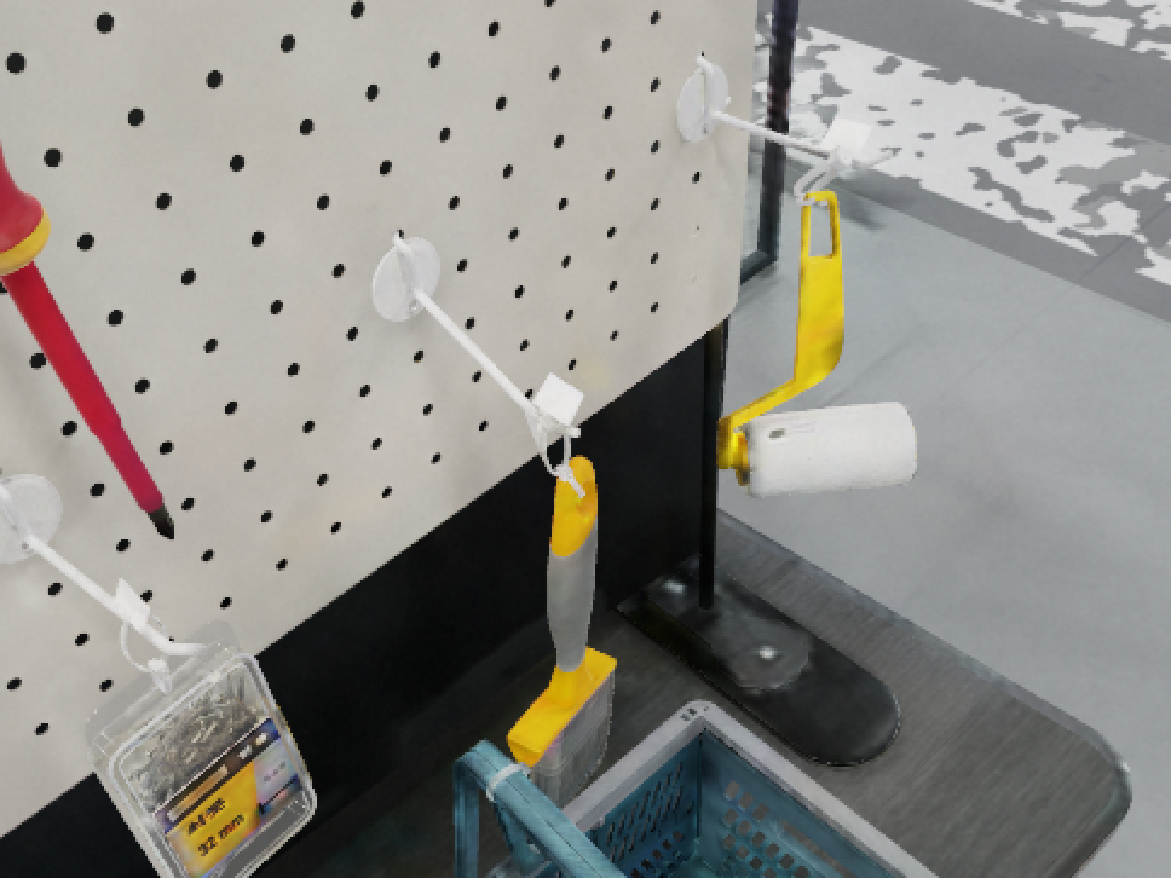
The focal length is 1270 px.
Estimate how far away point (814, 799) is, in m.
0.61
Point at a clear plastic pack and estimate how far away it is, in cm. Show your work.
Pixel: (238, 792)
Edge pixels: (109, 795), (270, 694)
Size in the image = sqrt((270 - 109)^2 + (795 - 694)^2) = 190 px
True size: about 6.6 cm
Distance from the camera = focal length * true size / size in the image = 1270 * 6.6 / 190 = 44.1 cm
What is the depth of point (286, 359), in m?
0.48
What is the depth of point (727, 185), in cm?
61.8
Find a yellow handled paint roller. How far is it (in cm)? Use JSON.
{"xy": [886, 458], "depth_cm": 63.0}
